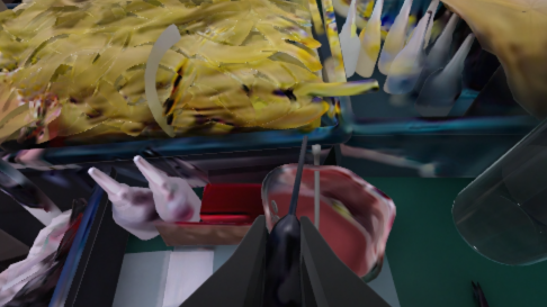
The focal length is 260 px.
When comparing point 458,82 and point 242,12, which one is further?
point 458,82

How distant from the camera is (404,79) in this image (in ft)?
0.980

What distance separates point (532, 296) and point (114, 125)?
1.084ft

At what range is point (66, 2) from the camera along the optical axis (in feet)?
0.673

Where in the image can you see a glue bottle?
(169, 193)

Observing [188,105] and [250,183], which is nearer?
[188,105]

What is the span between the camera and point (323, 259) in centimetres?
7.3

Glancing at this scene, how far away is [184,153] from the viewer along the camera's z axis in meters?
0.184

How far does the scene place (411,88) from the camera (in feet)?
1.027

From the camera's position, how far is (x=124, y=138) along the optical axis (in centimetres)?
19.5

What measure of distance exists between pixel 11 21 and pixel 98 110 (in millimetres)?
114

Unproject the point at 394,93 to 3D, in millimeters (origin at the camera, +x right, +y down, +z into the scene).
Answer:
(145, -71, 317)

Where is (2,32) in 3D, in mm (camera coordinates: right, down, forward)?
(-211, -95, 207)

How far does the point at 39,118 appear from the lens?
0.651 ft

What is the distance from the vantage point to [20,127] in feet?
0.665

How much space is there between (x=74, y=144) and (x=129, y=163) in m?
0.039

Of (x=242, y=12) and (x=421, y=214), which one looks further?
(x=421, y=214)

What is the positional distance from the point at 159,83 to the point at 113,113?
0.124ft
